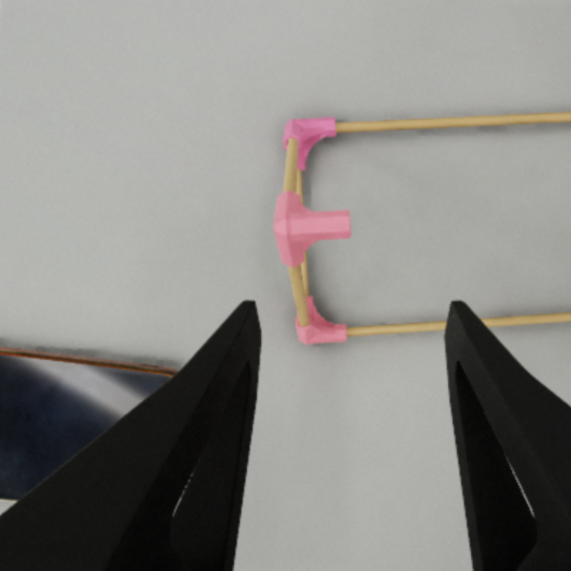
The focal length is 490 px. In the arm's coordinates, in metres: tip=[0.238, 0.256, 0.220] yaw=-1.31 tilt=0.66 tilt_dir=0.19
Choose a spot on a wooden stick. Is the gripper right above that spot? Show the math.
Wooden stick: pixel (404, 126)
Spot straight below the gripper: (339, 274)
Gap right in the image ≈ 0.032 m
Gap up in the image ≈ 0.073 m
Image right, in the arm's axes = (cos(yaw), sin(yaw)) = (cos(-1.31), sin(-1.31)) = (0.258, -0.966)
Image up, in the arm's axes = (-sin(yaw), cos(yaw)) = (0.966, 0.258)
Move = gap right × image right + gap up × image up = 0.032 × (0.258, -0.966) + 0.073 × (0.966, 0.258) = (0.079, -0.012) m
New position = tip + move = (0.238, 0.256) + (0.079, -0.012) = (0.317, 0.244) m
Length of the move = √(0.079² + (-0.012)²) = 0.080 m
Lined up (within 0.02 m)? 0.080 ≥ 0.02, so no
